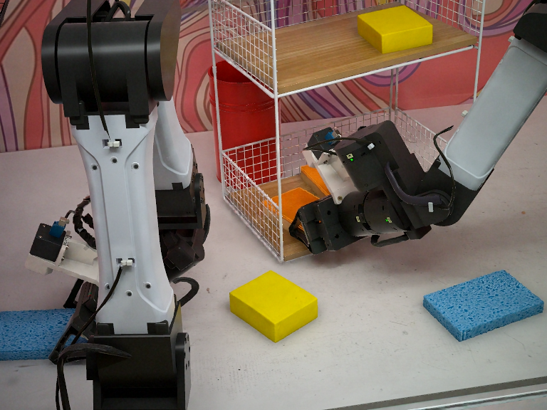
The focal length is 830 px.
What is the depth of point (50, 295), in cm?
105.6
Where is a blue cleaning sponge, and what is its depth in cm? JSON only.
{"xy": [488, 312], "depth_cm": 96.8}
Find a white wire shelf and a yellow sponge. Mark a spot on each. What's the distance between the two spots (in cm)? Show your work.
White wire shelf: pixel (320, 43), depth ≈ 109.2 cm
Yellow sponge: pixel (402, 20), depth ≈ 106.8 cm
Gap across the image ≈ 10.7 cm
Depth gap = 109.2 − 106.8 = 2.4 cm
Distance = √(gap across the image² + depth gap²) = √(10.7² + 2.4²) = 11.0 cm
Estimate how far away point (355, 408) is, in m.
0.874
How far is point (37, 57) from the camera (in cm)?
138.3
